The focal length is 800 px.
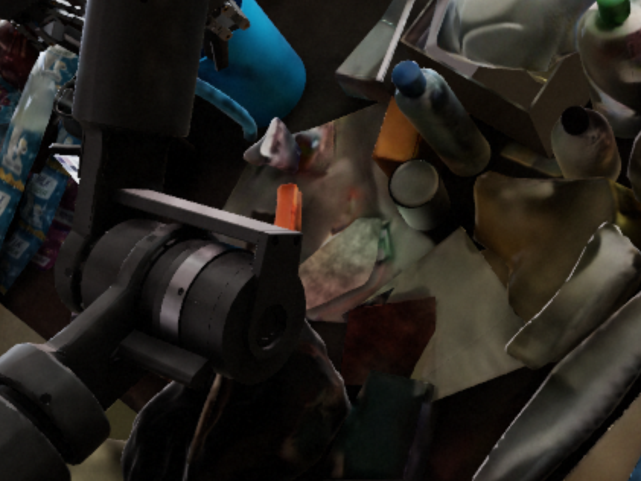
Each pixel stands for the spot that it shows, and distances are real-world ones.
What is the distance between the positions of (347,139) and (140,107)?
0.54m

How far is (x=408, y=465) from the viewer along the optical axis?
764 millimetres

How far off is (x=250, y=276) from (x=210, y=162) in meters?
0.67

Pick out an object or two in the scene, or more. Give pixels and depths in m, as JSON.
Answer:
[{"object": "paper sheet", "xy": [483, 302], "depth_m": 0.798}, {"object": "bottle", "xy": [576, 157], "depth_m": 0.747}]

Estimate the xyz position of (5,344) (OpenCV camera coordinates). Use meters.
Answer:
(-0.780, 0.260, 2.093)

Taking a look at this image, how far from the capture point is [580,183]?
747 mm

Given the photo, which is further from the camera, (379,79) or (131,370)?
(379,79)

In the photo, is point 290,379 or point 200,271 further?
point 290,379

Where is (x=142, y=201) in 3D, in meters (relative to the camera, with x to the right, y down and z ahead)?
(-0.099, -0.022, 0.462)

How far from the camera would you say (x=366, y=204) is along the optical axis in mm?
933

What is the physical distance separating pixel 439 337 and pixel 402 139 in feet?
0.69

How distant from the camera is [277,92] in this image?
98.0cm

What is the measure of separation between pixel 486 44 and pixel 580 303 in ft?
0.86

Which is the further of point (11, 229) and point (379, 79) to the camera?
point (11, 229)

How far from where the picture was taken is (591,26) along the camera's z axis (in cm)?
69.6

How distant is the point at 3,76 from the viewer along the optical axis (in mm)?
1157

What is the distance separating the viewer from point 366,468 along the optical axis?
776 mm

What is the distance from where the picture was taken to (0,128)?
1.17m
